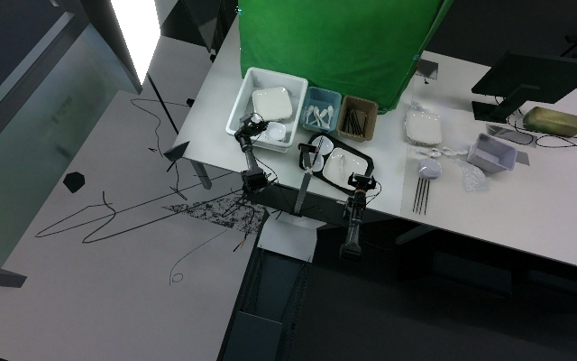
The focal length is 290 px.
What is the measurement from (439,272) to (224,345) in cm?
151.5

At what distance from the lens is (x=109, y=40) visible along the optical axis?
1197 millimetres

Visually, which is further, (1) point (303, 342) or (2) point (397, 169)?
(1) point (303, 342)

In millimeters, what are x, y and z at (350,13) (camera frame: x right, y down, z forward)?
(304, -819, 1435)

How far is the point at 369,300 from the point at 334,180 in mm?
1077

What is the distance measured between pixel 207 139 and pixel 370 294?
64.90 inches

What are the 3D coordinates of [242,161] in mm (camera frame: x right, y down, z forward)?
(-282, -118, 1770)

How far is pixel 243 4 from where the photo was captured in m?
1.507

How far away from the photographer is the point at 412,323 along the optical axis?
7.126ft

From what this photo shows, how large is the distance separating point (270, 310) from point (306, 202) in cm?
60.5

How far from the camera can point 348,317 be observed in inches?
84.96

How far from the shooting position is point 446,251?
72.57 inches

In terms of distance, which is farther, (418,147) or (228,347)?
(418,147)

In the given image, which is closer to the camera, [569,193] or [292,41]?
[292,41]

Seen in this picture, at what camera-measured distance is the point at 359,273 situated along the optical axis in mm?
2290

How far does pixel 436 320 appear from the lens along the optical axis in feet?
7.189

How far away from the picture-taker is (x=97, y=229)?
2.268 metres

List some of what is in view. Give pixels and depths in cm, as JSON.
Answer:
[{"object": "white plate", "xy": [333, 171], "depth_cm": 177.3}, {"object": "brown bin", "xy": [369, 130], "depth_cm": 185.8}, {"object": "teal bin", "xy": [327, 99], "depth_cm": 196.2}, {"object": "white dish", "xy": [429, 167], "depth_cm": 176.7}, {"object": "light grey box", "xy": [499, 156], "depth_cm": 189.5}]
